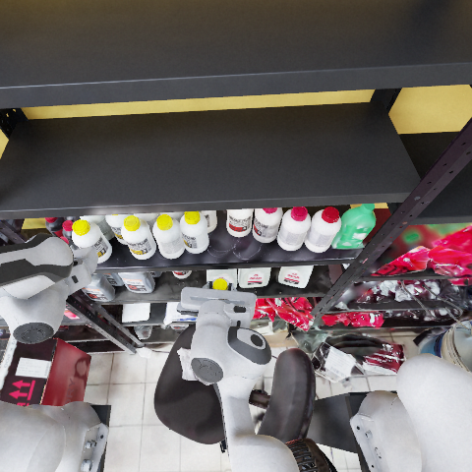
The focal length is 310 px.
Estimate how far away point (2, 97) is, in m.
0.428
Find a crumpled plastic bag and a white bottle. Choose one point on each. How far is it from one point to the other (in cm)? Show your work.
Crumpled plastic bag: at (388, 291), depth ≈ 141.3 cm
White bottle: at (285, 240), depth ≈ 89.4 cm
Offset in the image plane ≈ 64.5 cm
Depth offset = 141.3 - 89.4 = 51.9 cm
Straight-line distance = sqrt(offset in the image plane^2 + depth offset^2) = sqrt(64.5^2 + 51.9^2) = 82.8 cm
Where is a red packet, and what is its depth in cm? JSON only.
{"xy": [410, 265], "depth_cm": 106.5}
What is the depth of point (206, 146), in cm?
73.6
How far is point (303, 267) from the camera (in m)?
1.051
